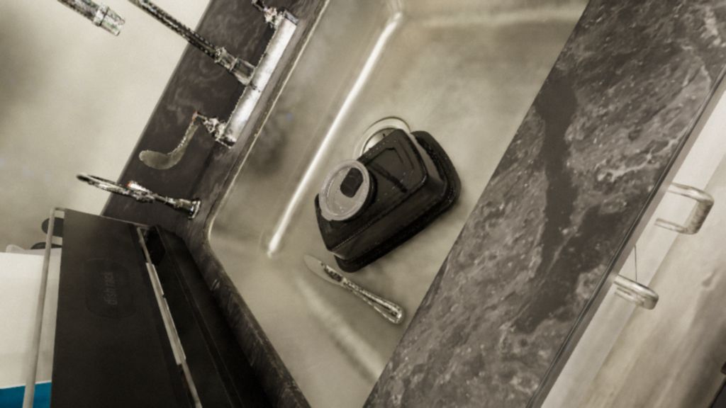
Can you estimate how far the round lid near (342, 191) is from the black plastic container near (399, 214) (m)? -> 0.094
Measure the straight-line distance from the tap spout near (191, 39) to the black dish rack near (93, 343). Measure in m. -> 0.404
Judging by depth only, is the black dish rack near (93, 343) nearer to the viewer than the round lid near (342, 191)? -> yes
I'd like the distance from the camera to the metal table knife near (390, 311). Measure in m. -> 0.398
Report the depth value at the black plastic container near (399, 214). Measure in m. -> 0.409
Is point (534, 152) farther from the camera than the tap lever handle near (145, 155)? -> no
